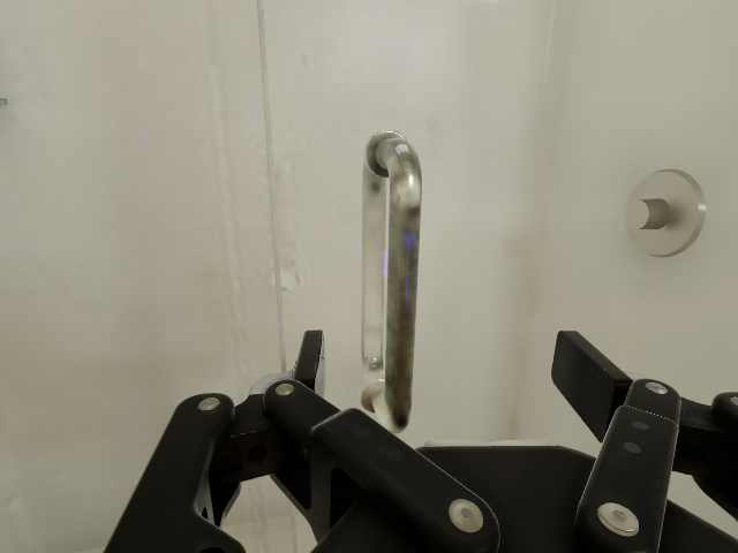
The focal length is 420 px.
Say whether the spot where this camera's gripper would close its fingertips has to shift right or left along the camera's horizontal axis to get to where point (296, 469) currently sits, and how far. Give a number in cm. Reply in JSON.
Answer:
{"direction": "left", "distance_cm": 4.7}

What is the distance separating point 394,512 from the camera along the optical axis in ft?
0.241

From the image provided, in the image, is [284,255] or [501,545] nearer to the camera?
[501,545]

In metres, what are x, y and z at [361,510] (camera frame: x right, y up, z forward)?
(-0.001, -0.044, 0.077)

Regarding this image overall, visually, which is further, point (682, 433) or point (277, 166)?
point (277, 166)

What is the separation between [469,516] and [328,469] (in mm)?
33

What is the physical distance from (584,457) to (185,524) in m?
0.080

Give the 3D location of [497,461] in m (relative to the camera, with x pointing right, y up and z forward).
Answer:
(0.027, -0.040, 0.089)

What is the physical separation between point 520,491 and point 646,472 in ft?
0.075

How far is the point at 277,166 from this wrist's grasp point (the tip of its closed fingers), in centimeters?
92.5

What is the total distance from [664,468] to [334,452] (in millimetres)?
63

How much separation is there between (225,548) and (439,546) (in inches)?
1.34

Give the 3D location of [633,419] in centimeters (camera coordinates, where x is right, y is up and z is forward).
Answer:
(5.8, -3.1, 9.1)

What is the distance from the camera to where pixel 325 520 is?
9.4cm

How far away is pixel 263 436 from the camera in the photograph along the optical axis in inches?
4.17

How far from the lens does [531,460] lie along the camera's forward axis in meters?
0.089

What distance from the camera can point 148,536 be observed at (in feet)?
0.225

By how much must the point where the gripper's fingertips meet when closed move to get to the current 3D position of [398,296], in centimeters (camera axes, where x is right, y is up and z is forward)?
(-0.7, 1.2, 10.8)

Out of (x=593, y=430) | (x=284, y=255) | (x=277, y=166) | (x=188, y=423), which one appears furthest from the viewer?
(x=284, y=255)

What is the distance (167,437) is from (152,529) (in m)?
0.025

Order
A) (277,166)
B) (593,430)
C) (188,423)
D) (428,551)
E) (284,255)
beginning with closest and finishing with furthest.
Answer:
(428,551) < (188,423) < (593,430) < (277,166) < (284,255)

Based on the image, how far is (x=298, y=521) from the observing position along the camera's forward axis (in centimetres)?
131.8

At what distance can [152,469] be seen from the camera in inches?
3.26

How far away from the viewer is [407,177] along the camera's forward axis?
255 millimetres

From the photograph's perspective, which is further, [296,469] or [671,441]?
[296,469]

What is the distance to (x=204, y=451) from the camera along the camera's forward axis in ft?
0.292

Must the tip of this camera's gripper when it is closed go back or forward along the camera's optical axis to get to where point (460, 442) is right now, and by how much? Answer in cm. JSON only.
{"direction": "back", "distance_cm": 7.4}
